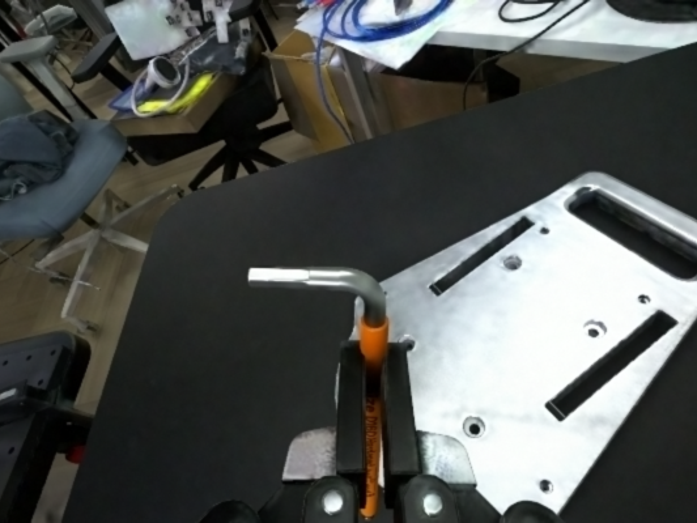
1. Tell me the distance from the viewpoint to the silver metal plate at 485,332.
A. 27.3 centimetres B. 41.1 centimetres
A
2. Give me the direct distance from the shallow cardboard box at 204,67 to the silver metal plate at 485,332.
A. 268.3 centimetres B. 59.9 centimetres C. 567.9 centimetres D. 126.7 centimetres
D
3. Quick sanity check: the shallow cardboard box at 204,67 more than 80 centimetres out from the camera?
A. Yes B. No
A
